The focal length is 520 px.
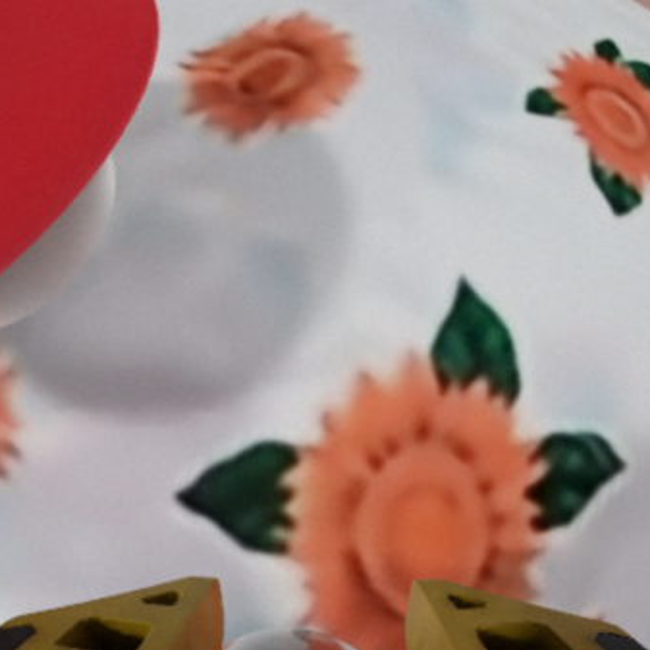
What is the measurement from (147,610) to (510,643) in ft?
0.18

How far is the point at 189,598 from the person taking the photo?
71mm

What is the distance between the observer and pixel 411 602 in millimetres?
82

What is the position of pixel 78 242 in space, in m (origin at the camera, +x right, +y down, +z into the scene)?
(-0.071, -0.025, 0.139)

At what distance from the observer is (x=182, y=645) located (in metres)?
0.06

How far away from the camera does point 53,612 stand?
60 mm

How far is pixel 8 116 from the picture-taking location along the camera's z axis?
0.311 ft

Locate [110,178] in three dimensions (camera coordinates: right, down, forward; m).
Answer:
(-0.066, -0.048, 0.152)

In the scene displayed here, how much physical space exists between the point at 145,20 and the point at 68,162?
0.139 feet

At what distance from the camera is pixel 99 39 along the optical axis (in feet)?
0.34

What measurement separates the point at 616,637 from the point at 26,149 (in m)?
0.13

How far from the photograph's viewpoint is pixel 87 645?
0.06 metres

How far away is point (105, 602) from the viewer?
0.07 m

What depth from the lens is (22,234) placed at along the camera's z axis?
85 millimetres

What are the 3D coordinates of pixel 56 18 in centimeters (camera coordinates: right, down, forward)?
(-6.5, -8.0, 10.5)
